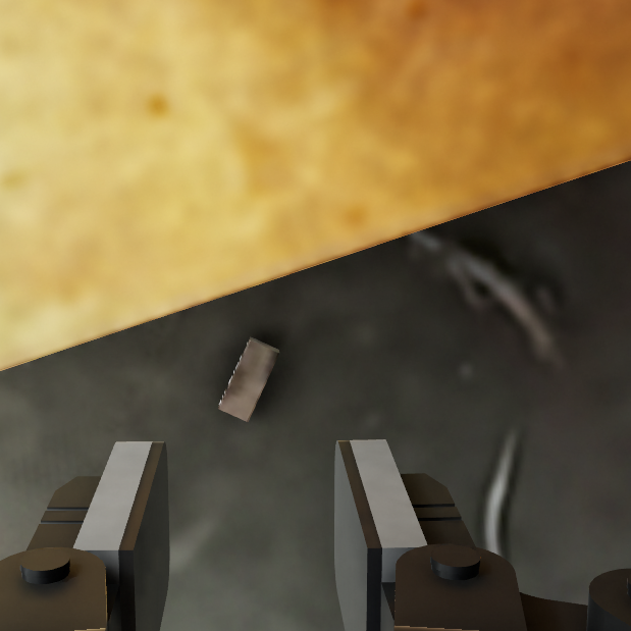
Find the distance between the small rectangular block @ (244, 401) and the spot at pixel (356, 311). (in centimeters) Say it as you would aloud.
Three centimetres.
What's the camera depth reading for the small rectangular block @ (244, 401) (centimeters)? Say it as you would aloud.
Twenty-one centimetres.
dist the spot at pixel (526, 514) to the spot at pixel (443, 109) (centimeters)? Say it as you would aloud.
Nine centimetres.
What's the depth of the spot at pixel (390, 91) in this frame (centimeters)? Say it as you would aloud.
Sixteen centimetres.
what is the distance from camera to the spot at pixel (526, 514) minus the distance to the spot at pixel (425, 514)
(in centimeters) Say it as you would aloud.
Seven centimetres.
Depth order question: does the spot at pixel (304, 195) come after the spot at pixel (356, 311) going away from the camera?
No.
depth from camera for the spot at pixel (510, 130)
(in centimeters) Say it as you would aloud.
Sixteen centimetres.
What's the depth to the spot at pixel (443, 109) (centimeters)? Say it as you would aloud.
Sixteen centimetres.
